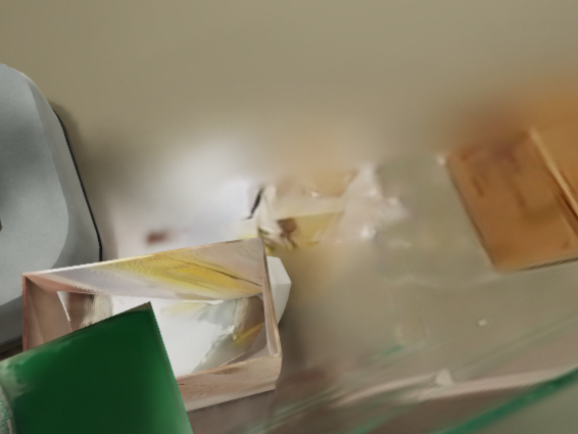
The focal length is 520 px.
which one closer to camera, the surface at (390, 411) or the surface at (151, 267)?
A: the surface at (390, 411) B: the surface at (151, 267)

B

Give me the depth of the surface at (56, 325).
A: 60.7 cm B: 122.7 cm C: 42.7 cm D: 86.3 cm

D

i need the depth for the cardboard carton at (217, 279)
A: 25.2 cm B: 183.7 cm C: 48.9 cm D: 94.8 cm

D

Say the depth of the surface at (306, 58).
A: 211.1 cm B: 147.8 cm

B

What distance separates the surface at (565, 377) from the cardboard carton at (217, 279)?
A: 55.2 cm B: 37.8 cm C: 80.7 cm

C

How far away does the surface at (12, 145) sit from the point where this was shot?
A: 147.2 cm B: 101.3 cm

B

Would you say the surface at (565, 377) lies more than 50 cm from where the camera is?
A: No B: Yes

B

